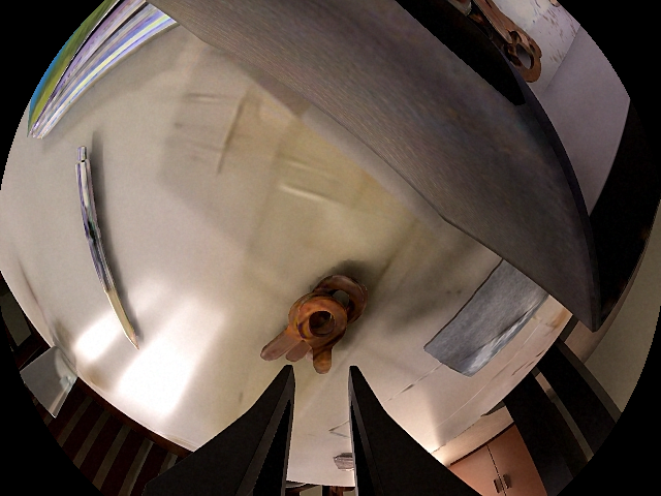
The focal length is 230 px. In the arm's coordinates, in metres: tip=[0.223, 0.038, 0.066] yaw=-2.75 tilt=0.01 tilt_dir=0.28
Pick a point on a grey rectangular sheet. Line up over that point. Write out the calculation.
Grey rectangular sheet: pixel (460, 337)
Going straight down, the gripper lands at: (321, 364)
Offset right in the image: about 0.071 m
Offset up in the image: about 0.004 m
Image right, in the arm's axes = (cos(yaw), sin(yaw)) = (cos(-2.75), sin(-2.75)) = (-0.924, -0.382)
Image up, in the arm's axes = (-sin(yaw), cos(yaw)) = (0.382, -0.924)
Move = offset right * image right + offset up * image up = 0.071 * (-0.924, -0.382) + 0.004 * (0.382, -0.924) = (-0.064, -0.031) m
Target = tip + move = (0.223, 0.038) + (-0.064, -0.031) = (0.159, 0.007) m
Distance to move = sqrt((-0.064)^2 + (-0.031)^2) = 0.071 m
Lined up already (within 0.02 m)? 0.071 >= 0.02, so no
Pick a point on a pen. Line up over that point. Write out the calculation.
Pen: pixel (85, 209)
Going straight down, the gripper lands at: (321, 364)
Offset right in the image: about -0.126 m
Offset up in the image: about 0.078 m
Image right, in the arm's axes = (cos(yaw), sin(yaw)) = (cos(-2.75), sin(-2.75)) = (-0.924, -0.382)
Image up, in the arm's axes = (-sin(yaw), cos(yaw)) = (0.382, -0.924)
Move = offset right * image right + offset up * image up = -0.126 * (-0.924, -0.382) + 0.078 * (0.382, -0.924) = (0.146, -0.024) m
Target = tip + move = (0.223, 0.038) + (0.146, -0.024) = (0.369, 0.014) m
Distance to move = sqrt(0.146^2 + (-0.024)^2) = 0.148 m
Lined up already (within 0.02 m)? 0.148 >= 0.02, so no
